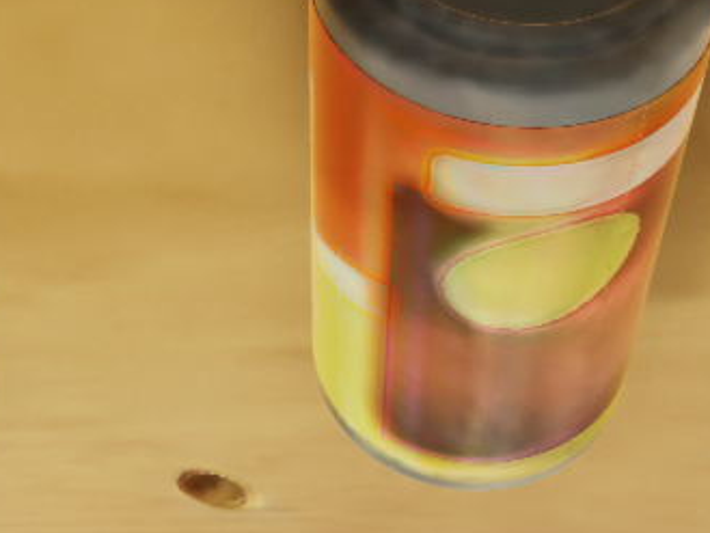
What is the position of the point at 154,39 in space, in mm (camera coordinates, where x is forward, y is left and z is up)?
(141, 18, 21)

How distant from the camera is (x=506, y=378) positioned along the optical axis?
12.2cm

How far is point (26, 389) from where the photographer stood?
0.646ft

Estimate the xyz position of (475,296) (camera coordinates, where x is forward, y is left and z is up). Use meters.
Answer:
(0.114, -0.009, -0.002)

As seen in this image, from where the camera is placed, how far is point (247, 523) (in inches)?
8.38

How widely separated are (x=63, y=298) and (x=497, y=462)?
66 mm

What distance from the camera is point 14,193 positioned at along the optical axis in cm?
16.5

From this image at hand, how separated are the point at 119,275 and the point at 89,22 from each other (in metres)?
0.039

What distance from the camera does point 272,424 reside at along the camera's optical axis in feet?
0.626

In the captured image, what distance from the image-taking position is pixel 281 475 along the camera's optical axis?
0.200 m

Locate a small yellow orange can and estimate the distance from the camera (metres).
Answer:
(465, 156), 0.102 metres

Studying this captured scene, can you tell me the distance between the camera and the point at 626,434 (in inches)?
6.93

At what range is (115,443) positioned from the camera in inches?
7.99
